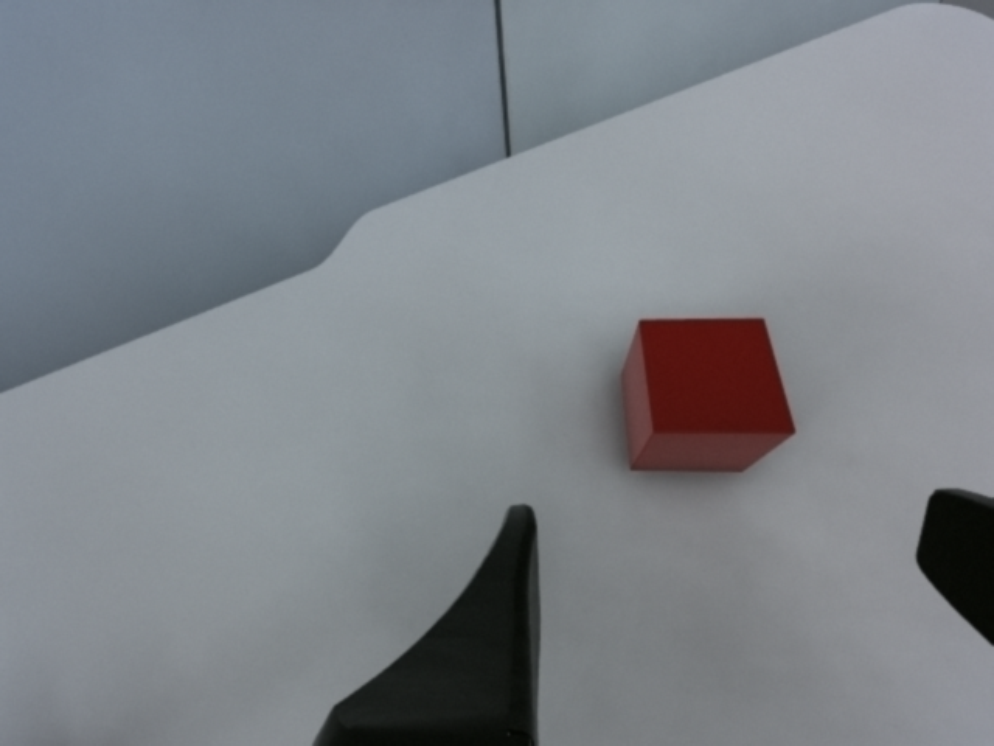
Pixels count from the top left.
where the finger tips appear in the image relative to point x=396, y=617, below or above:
Above.
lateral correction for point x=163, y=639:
Left: 18.7 cm.
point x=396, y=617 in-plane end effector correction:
Left: 9.5 cm / down: 7.6 cm.
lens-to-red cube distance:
16.7 cm.
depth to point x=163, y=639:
18.4 cm.
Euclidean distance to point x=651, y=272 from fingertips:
17.0 cm.
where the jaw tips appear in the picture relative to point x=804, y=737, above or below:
Above.
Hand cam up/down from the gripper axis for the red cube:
Up.
